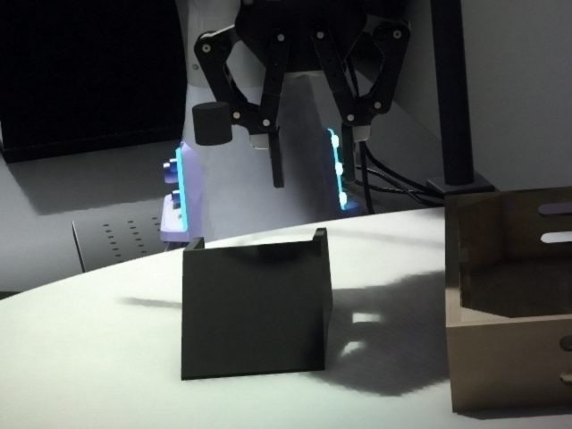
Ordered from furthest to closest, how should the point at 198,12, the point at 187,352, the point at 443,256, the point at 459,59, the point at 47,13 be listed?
the point at 47,13
the point at 459,59
the point at 198,12
the point at 443,256
the point at 187,352

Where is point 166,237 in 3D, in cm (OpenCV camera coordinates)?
(-10.9, 2.1, 198.2)

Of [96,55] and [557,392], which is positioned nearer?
[557,392]

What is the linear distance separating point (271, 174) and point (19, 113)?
2.473ft

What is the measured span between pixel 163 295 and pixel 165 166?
52.2 centimetres

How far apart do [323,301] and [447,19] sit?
3.037 feet

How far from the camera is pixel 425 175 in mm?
2387

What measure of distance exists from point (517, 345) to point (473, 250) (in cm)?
27.0

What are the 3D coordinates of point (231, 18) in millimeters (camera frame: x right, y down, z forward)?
(-47, -172, 1907)

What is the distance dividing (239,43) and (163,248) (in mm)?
300

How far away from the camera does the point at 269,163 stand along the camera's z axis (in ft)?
6.355

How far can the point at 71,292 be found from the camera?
1.554 meters

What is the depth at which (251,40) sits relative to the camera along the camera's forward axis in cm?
137.3

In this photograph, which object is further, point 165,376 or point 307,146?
point 307,146

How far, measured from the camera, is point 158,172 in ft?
8.295

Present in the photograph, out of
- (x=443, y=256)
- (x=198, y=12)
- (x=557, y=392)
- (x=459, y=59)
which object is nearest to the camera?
(x=557, y=392)

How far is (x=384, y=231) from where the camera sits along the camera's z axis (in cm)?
163.2

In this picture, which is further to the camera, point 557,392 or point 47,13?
point 47,13

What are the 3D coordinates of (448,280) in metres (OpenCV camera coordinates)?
(0.098, 0.040, 1.316)

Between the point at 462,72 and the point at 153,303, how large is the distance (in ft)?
2.743

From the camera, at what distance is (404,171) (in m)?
2.416

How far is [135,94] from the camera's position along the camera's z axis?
264.7 centimetres

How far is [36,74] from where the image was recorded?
2.603m
